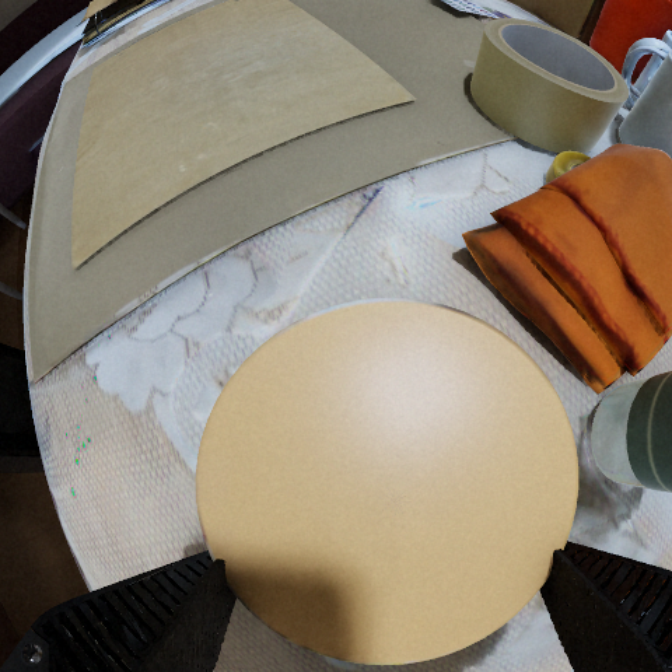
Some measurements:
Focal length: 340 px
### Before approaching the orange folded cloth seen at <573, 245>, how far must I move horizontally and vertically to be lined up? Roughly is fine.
8 cm right and 9 cm up, roughly.

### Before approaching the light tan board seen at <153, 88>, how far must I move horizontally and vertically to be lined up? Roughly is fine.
18 cm left and 24 cm up, roughly.

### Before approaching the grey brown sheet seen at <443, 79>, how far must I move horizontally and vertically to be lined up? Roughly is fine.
5 cm right and 21 cm up, roughly.

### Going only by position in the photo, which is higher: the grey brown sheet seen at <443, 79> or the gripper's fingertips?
The grey brown sheet seen at <443, 79> is higher in the photo.

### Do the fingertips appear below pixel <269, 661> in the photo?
No.

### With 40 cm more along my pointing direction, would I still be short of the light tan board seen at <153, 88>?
No

